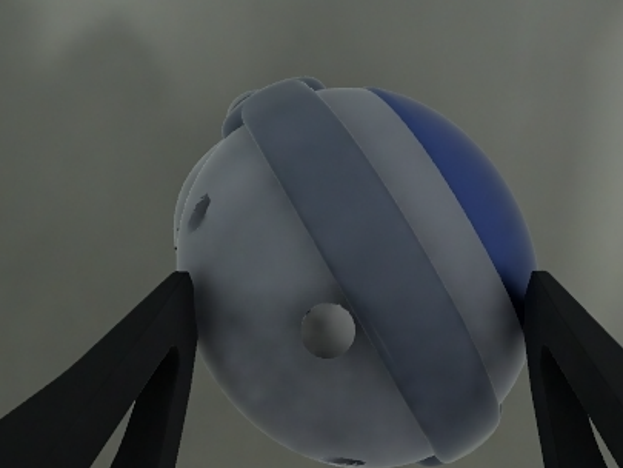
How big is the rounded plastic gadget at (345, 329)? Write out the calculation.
Physical span ≈ 8.4 cm
Opposite edges: (329, 464), (374, 87)
Apparent span = √((374 − 329)² + (464 − 87)²) = 380 px
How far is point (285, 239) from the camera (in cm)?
10.6
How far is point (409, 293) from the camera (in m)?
0.102
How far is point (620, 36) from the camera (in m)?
0.290
